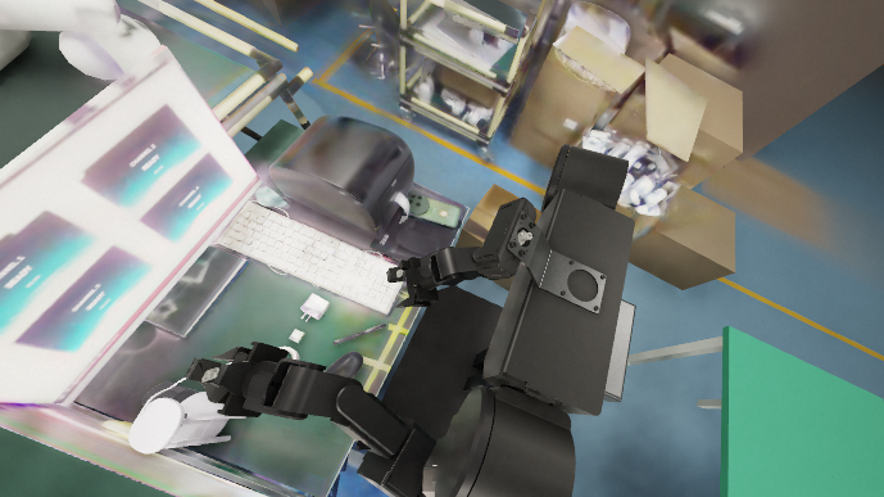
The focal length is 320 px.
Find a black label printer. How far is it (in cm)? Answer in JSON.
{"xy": [323, 162], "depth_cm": 72.6}
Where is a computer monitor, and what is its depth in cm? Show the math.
Location: (127, 197)
Opposite edges: (9, 161), (163, 296)
Span in the image = sqrt((163 - 9)^2 + (296 - 161)^2) = 205 px
Physical span: about 31.9 cm
Depth = focal length * physical span / span in the image = 320 * 31.9 / 205 = 49.8 cm
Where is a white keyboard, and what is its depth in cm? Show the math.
Location: (357, 285)
Opposite edges: (233, 220), (397, 294)
Span in the image = sqrt((397 - 233)^2 + (294 - 220)^2) = 180 px
Physical span: about 44.3 cm
Depth = focal length * physical span / span in the image = 320 * 44.3 / 180 = 78.8 cm
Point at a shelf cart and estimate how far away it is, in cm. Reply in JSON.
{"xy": [470, 96], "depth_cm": 187.5}
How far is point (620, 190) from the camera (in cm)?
46.5
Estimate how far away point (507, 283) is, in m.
1.658
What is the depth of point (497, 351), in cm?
38.0
